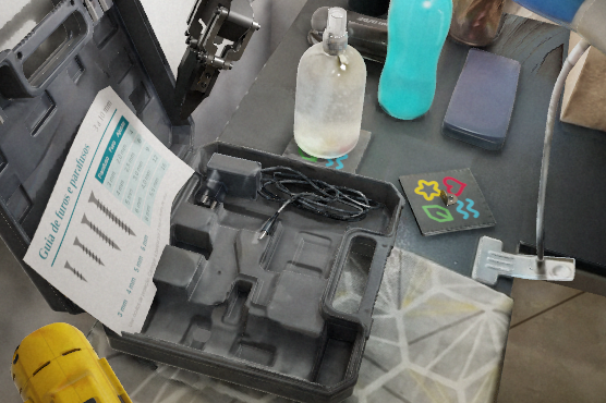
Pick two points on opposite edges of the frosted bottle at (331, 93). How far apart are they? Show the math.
Actual size ≈ 7.4 cm
Opposite edges: (296, 90), (363, 97)
Apparent size = sqrt((363 - 296)^2 + (97 - 90)^2) = 67 px
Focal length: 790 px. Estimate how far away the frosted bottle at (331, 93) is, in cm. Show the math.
Depth = focal length * actual size / apparent size = 790 * 7.4 / 67 = 87.3 cm
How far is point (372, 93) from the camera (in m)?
1.00
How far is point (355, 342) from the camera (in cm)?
69.6
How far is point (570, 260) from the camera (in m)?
0.79
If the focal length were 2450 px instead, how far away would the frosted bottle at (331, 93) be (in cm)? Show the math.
Depth = focal length * actual size / apparent size = 2450 * 7.4 / 67 = 270.6 cm
